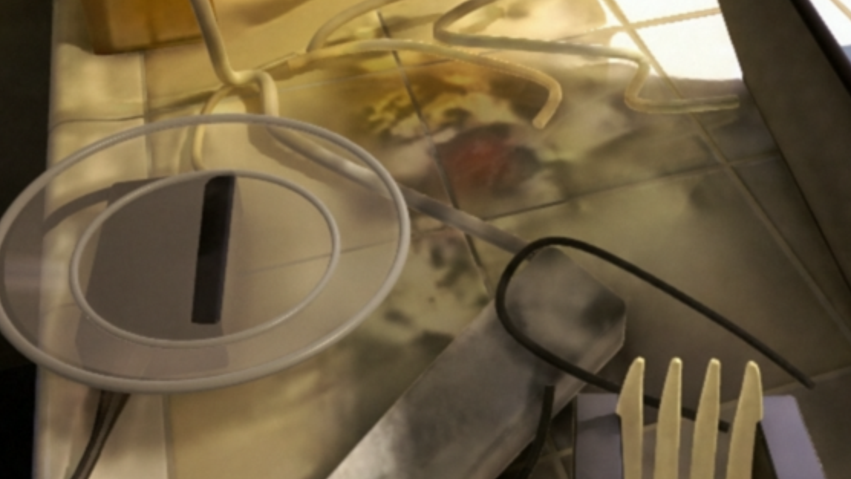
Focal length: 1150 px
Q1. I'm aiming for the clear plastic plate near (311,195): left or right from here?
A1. left

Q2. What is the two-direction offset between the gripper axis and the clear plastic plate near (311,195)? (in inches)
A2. left by 6 inches, down by 3 inches

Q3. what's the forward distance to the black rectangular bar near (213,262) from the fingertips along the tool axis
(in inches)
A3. 14 inches

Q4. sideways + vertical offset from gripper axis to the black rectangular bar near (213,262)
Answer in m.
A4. left by 0.19 meters, down by 0.09 meters

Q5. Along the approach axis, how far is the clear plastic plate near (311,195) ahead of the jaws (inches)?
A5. 15 inches

